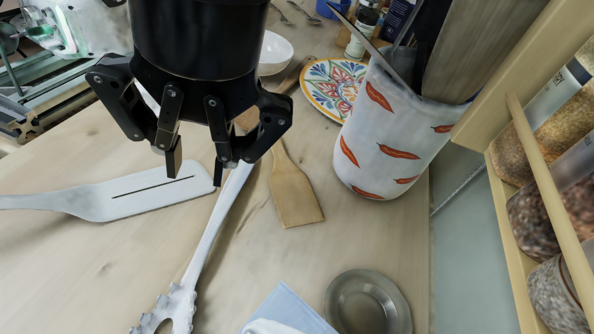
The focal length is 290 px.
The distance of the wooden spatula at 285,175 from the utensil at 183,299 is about 20.2 cm.
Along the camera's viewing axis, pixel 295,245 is 35.6 cm out.
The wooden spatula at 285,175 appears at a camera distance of 41.7 cm.
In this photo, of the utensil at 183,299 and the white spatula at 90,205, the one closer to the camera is the utensil.
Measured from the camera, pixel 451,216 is 39.3 cm away.
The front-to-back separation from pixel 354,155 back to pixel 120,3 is 12.0 cm.
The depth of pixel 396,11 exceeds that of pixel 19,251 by 40.8 cm.
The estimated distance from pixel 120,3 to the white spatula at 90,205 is 39.5 cm.
